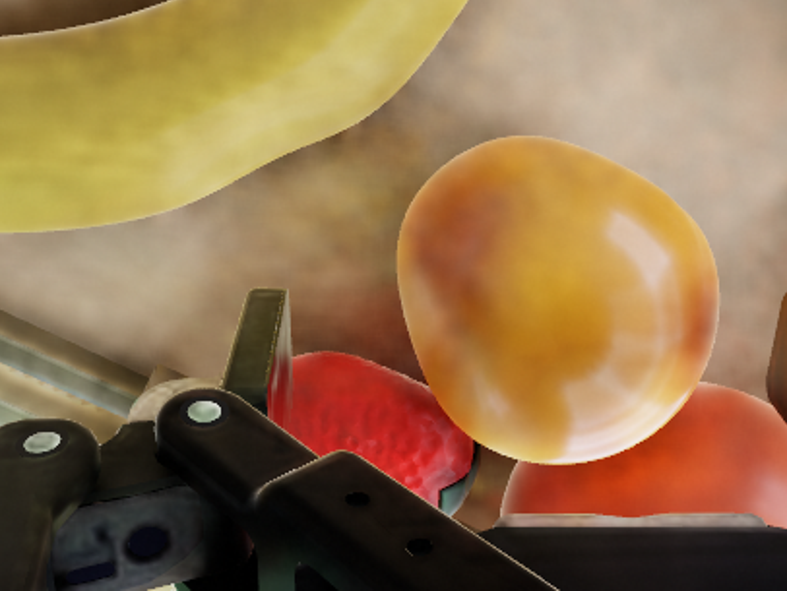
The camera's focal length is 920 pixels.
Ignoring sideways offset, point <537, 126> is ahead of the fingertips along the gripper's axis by 3.3 cm.
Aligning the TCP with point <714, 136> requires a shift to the right.
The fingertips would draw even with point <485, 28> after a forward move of 3.3 cm.
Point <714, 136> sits 19.4 cm from the camera.
